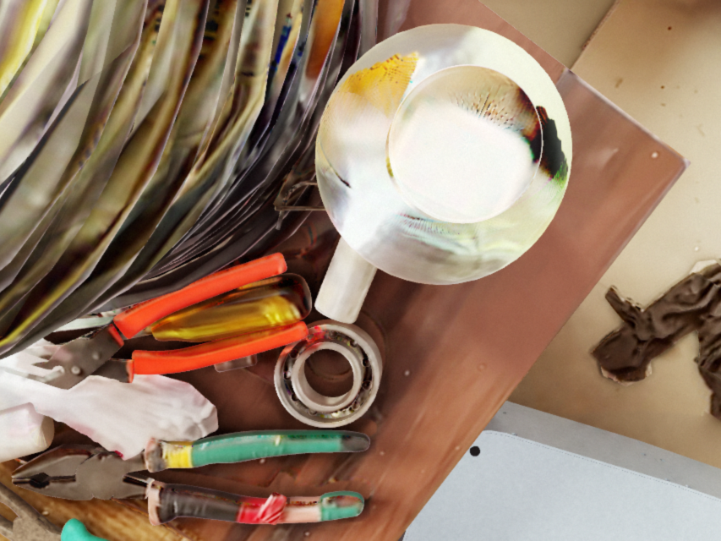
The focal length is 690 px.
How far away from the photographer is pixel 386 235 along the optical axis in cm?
19.4

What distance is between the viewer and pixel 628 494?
0.776 m

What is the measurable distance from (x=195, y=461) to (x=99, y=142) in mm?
239

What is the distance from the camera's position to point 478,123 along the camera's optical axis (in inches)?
5.49

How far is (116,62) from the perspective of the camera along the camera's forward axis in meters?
0.169

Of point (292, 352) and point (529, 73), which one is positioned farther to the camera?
point (292, 352)

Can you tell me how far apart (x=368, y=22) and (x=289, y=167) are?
8.5 cm

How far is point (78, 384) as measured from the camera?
0.378 metres

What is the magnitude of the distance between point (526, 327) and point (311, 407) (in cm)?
12.6

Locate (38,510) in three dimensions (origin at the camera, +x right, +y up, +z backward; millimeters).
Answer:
(-186, -139, -403)

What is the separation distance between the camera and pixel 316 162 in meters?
0.211

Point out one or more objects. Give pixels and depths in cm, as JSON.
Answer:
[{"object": "pliers", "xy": [61, 467], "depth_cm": 38.8}, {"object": "red handled wire cutter", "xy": [94, 352], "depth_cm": 37.0}, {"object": "dark rag", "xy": [693, 308], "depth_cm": 106.3}, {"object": "steel ball bearing", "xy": [367, 382], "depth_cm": 37.4}]

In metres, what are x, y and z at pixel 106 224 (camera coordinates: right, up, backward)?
(-0.070, 0.013, -0.193)

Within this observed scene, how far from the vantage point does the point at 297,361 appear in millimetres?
371

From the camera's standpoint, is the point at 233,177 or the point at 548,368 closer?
the point at 233,177

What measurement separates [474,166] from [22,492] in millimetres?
372

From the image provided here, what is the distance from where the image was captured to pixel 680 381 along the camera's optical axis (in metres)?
1.104

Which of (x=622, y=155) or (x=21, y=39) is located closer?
(x=21, y=39)
